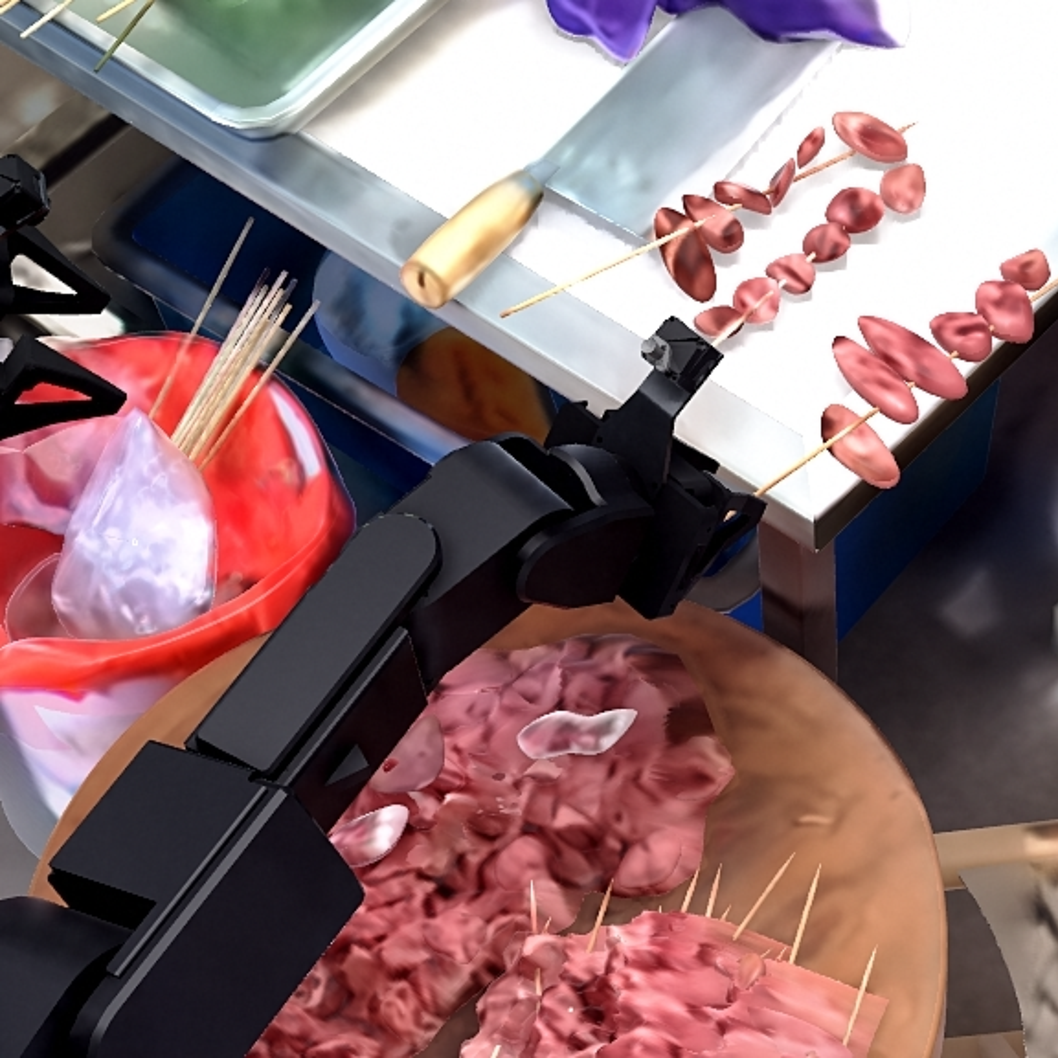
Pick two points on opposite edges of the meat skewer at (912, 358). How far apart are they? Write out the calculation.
True size ≈ 6.7 cm
Opposite edges: (865, 314), (956, 398)
Size in pixels = √((956 − 865)² + (398 − 314)²) = 124 px
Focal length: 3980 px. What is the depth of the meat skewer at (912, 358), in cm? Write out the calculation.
Depth = focal length × true size / size in pixels = 3980 × 6.7 / 124 = 215.0 cm
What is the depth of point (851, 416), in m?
2.058
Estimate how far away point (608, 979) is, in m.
1.950
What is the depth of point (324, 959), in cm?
202.2
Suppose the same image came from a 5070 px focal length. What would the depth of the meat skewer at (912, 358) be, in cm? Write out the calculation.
Depth = focal length × true size / size in pixels = 5070 × 6.7 / 124 = 273.9 cm
